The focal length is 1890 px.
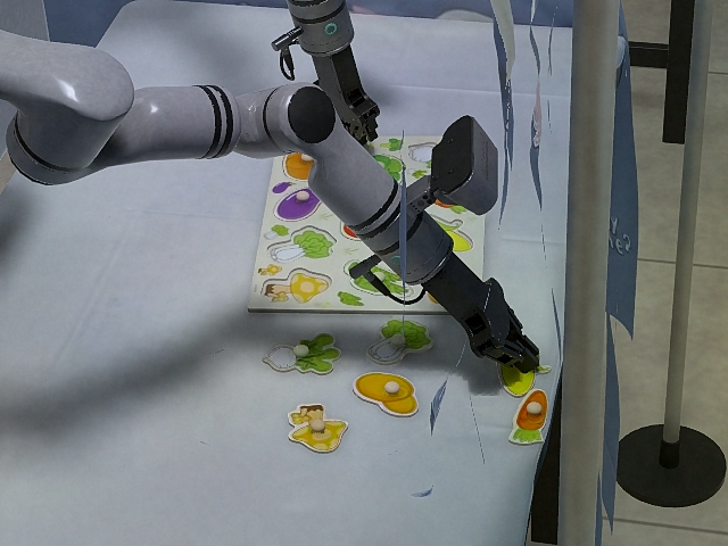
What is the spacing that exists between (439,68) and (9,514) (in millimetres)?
796

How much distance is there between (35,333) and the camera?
178.3 cm

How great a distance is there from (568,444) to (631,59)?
7.463 ft

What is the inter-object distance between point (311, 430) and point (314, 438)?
11mm

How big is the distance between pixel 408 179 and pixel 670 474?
2.891 ft

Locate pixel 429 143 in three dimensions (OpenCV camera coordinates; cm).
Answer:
(6.9, -13.7, 200.8)

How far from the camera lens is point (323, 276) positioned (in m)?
1.830

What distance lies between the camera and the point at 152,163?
6.582 ft

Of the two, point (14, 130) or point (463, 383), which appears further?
point (463, 383)

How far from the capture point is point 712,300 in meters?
2.977

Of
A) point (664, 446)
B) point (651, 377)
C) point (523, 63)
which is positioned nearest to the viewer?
point (523, 63)

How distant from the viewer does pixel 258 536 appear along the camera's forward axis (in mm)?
1557

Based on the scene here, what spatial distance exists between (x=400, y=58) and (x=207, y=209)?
1.152 ft

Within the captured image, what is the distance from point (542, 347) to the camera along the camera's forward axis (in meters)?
1.736

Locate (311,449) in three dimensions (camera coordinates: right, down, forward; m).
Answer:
(-0.046, 0.153, 1.636)

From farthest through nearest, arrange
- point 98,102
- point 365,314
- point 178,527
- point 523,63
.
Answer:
point 523,63
point 365,314
point 178,527
point 98,102

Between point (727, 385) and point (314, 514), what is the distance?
137.1 centimetres

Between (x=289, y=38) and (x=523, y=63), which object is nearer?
(x=289, y=38)

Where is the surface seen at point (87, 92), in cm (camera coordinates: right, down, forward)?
(-20.2, -13.1, 137.7)

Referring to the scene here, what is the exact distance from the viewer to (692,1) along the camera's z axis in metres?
3.159

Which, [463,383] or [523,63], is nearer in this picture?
[463,383]

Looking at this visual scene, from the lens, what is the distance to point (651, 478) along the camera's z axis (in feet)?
8.681

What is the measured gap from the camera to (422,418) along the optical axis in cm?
166.5
